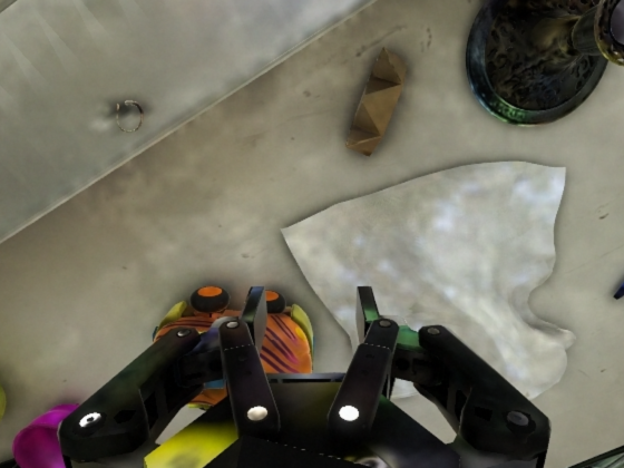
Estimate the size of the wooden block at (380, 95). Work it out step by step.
Actual span: about 6.4 cm
Edges: (358, 152), (396, 55)
Span in the image = sqrt((396 - 358)^2 + (152 - 55)^2) = 104 px
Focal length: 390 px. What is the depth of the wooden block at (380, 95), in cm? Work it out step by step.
Distance = focal length * actual span / span in the image = 390 * 6.4 / 104 = 24.0 cm
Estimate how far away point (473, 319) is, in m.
0.285
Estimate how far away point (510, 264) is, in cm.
29.0
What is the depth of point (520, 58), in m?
0.241
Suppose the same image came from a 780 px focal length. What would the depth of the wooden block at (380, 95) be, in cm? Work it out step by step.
Distance = focal length * actual span / span in the image = 780 * 6.4 / 104 = 48.0 cm
